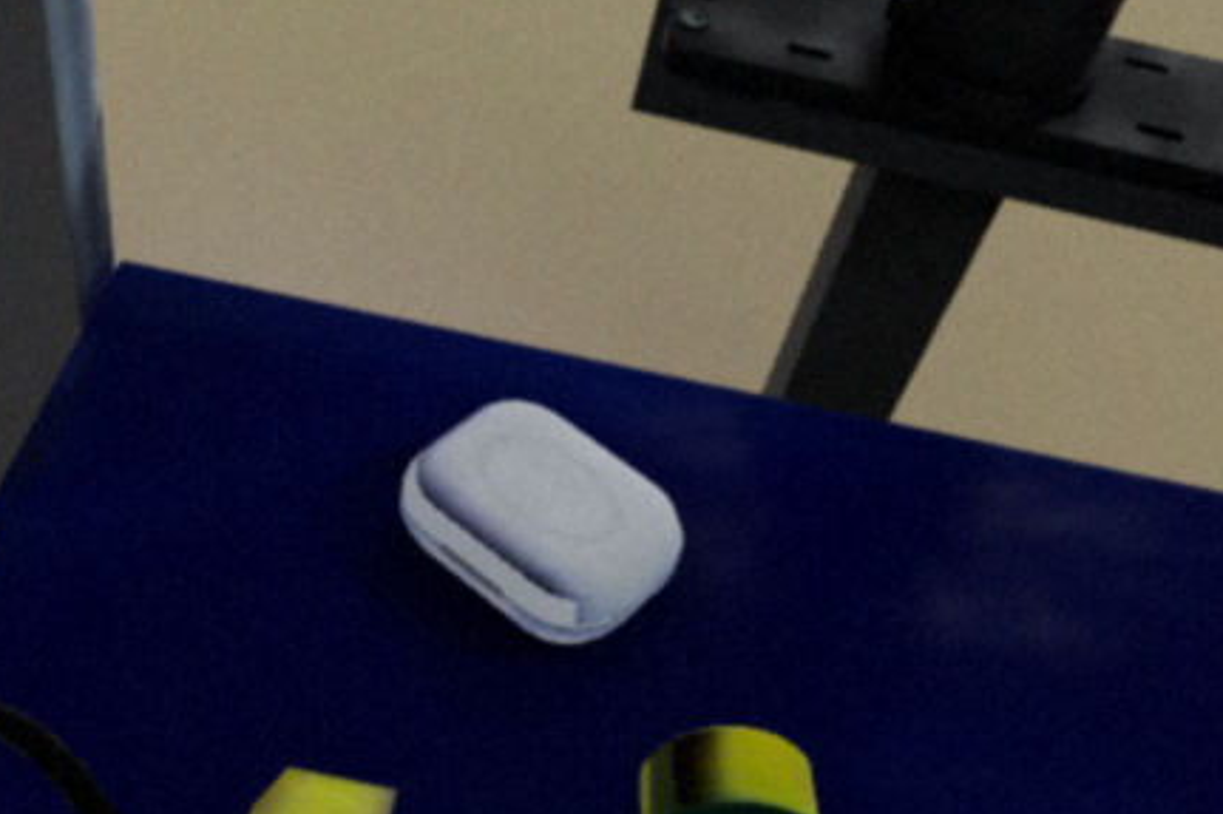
From the viewpoint of this photo, the white earbud case seen at (594, 526) is 30 centimetres away.
For the white earbud case seen at (594, 526), the width is 6 centimetres.
